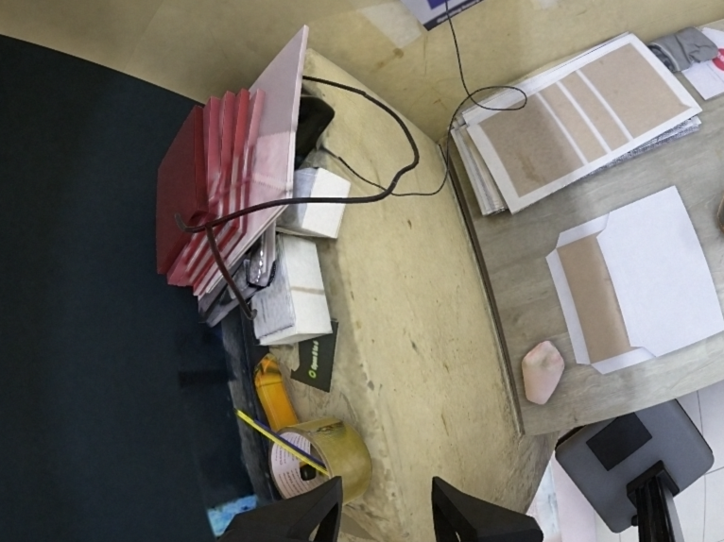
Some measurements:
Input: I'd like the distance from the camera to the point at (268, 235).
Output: 29.9 centimeters.
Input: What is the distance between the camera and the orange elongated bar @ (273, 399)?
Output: 32.9 centimeters.
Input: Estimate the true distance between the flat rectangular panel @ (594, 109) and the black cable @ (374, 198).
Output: 49.5 centimeters.
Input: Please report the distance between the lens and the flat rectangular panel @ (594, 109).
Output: 44.5 centimeters.
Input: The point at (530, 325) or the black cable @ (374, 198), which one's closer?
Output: The black cable @ (374, 198).
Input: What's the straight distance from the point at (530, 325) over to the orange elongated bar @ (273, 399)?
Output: 44.5 centimeters.
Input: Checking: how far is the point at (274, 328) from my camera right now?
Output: 30.0 centimeters.
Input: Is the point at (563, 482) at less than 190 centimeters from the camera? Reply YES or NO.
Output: YES.
